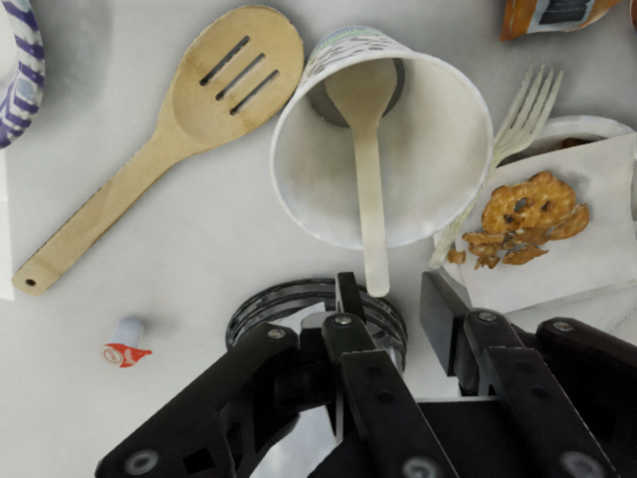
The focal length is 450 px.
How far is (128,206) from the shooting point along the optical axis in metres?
0.32

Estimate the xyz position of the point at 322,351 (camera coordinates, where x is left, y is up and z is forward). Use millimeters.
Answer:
(-1, -30, 120)

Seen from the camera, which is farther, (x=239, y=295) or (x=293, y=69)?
(x=239, y=295)

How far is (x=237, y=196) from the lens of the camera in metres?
0.32

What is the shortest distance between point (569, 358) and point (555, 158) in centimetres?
21.2

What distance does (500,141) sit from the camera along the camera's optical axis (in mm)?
267

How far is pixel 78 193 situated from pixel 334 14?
21.3cm

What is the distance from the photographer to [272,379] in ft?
0.38

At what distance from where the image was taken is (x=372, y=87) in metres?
0.25

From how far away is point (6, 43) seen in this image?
253 mm

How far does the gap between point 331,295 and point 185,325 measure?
140 mm

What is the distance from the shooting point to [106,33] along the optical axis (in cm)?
25.3

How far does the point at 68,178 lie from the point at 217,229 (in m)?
0.11

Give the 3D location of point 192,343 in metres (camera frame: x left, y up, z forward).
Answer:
(0.116, -0.096, 0.412)

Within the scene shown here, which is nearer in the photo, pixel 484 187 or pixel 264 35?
pixel 264 35

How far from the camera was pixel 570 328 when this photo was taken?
0.12 m

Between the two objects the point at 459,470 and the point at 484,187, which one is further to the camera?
the point at 484,187
